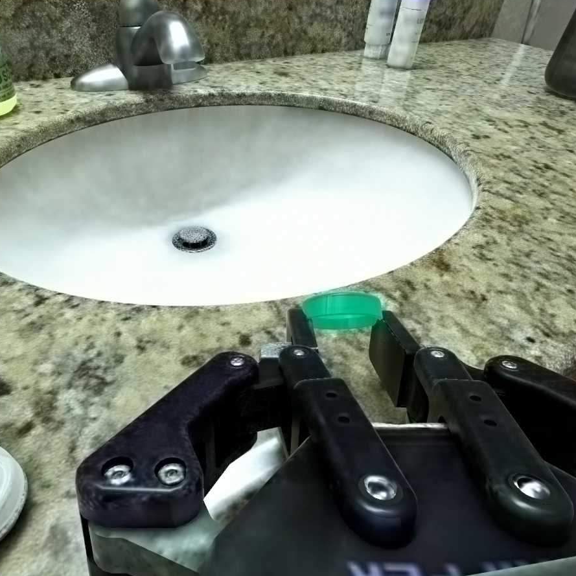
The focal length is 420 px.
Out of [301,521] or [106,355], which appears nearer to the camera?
[301,521]

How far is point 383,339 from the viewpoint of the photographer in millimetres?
152

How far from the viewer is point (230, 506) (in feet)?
0.442

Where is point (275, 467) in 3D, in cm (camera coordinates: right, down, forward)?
(-0.5, 6.5, 14.7)

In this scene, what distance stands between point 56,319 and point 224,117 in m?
0.415

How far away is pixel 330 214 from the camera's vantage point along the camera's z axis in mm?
534

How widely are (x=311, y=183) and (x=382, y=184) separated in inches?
3.80

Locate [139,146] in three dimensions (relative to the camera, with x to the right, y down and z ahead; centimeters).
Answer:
(-18.2, -17.3, 50.3)

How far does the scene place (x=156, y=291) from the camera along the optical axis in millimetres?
432

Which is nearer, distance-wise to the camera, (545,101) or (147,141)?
(147,141)

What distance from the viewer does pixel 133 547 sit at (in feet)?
0.231

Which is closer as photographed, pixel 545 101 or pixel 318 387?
pixel 318 387

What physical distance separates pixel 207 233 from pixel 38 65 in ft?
0.863

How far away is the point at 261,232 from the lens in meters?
0.540

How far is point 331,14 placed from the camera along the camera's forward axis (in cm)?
63.9

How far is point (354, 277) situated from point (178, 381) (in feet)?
0.965

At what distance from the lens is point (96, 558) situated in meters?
0.074
